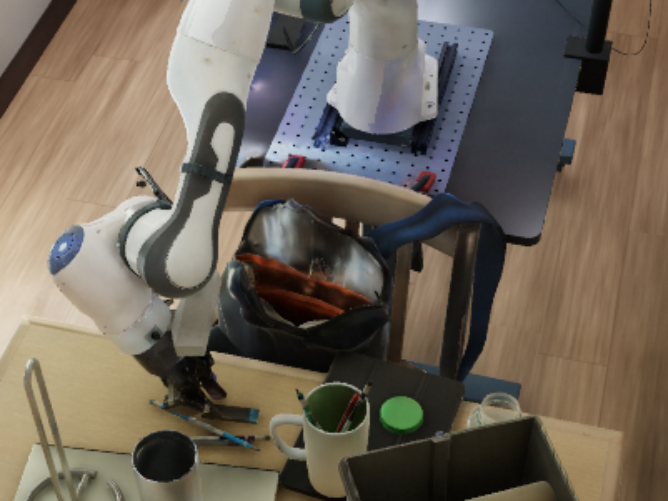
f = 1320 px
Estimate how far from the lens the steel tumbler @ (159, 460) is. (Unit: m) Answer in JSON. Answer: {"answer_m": 1.61}
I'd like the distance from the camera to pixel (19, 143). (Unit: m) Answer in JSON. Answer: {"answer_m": 3.46}
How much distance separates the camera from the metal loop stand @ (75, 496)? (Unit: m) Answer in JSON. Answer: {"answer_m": 1.71}
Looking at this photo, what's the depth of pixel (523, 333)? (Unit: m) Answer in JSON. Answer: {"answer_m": 2.99}
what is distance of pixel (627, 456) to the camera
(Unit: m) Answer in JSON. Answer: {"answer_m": 2.76}
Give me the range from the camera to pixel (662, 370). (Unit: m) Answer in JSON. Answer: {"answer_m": 2.92}
